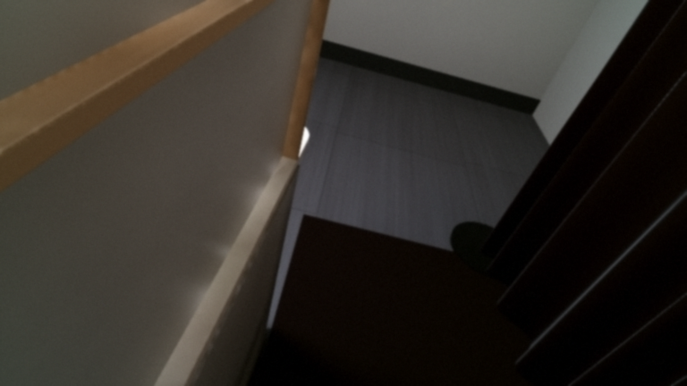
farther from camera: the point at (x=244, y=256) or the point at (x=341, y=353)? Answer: the point at (x=341, y=353)
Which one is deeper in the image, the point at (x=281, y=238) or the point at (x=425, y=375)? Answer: the point at (x=425, y=375)
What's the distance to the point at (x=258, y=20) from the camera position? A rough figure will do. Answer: 11 inches
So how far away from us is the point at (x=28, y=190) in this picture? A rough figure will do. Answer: 5 inches
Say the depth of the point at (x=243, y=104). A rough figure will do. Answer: 12 inches
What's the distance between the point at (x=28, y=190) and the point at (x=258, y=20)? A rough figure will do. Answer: 8 inches
